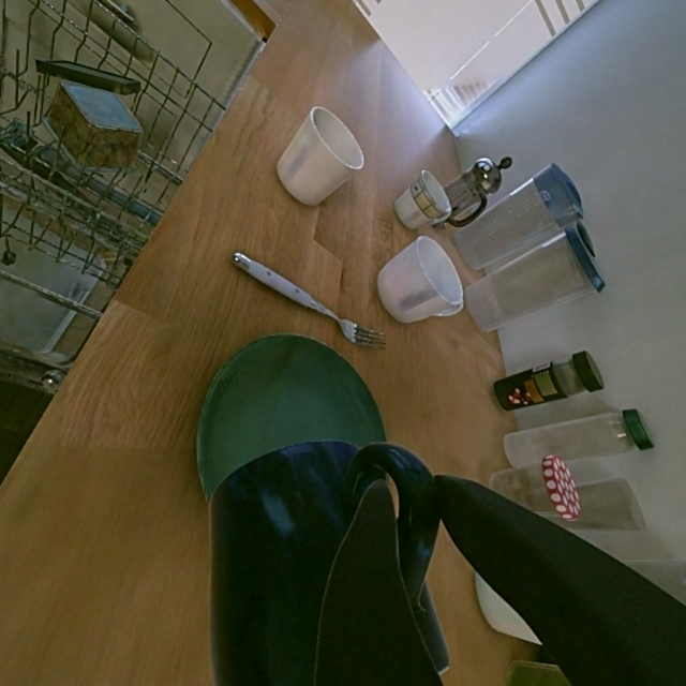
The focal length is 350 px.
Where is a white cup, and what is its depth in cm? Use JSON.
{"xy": [324, 152], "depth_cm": 38.9}
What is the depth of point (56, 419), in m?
0.20
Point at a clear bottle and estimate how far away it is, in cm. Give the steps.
Location: (554, 440)
Edge pixels: (566, 421), (572, 461)
Span in pixels = √((572 - 566)² + (461 - 421)²) = 40 px
True span ≈ 5.9 cm
Distance from the camera = focal length · true span / span in pixels = 350 · 5.9 / 40 = 51.6 cm
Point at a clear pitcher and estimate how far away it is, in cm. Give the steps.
Location: (520, 227)
Edge pixels: (495, 204), (517, 250)
Span in pixels = √((517 - 495)² + (250 - 204)²) = 51 px
True span ≈ 11.0 cm
Distance from the camera = focal length · true span / span in pixels = 350 · 11.0 / 51 = 75.5 cm
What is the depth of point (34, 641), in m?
0.17
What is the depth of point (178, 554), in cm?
21.7
